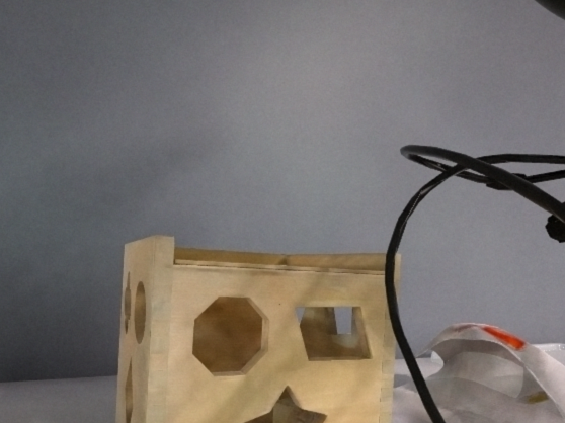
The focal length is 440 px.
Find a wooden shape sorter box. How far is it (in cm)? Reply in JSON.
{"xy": [177, 311], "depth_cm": 20.5}
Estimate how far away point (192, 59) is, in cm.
51.8
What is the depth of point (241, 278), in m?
0.22
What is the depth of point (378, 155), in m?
0.64
